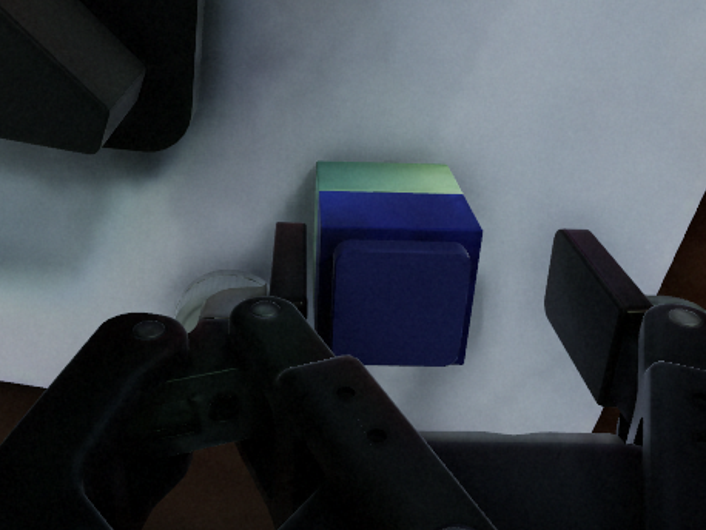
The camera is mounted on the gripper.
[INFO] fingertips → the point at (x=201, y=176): 6 cm
